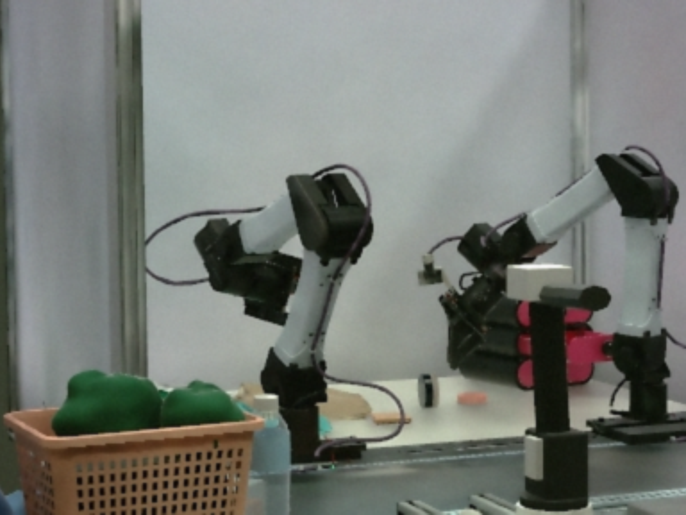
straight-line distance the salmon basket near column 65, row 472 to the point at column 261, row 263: 91 centimetres
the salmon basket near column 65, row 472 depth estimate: 180 centimetres
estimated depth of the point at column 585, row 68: 351 centimetres
